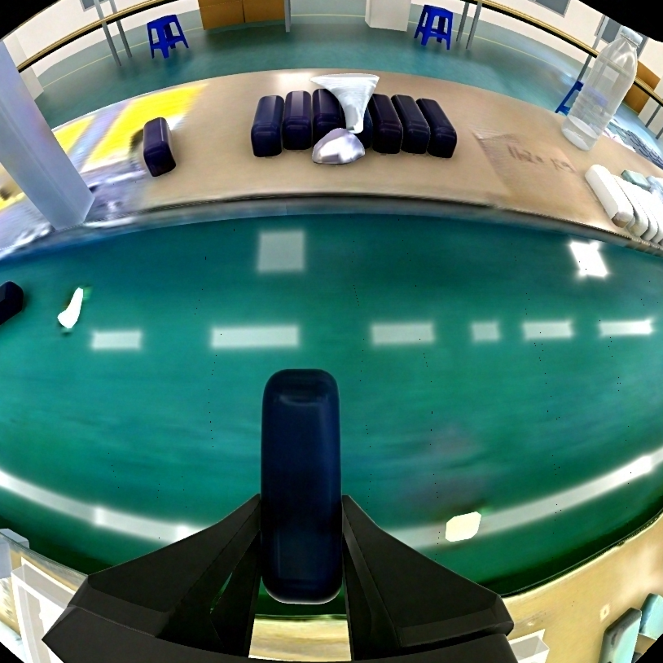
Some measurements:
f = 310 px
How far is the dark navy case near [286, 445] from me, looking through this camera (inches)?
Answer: 3.7 inches
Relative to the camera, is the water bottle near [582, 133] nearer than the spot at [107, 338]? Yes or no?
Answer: no
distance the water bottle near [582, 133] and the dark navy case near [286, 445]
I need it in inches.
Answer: 21.5 inches
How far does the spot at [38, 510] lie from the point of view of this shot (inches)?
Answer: 5.8 inches
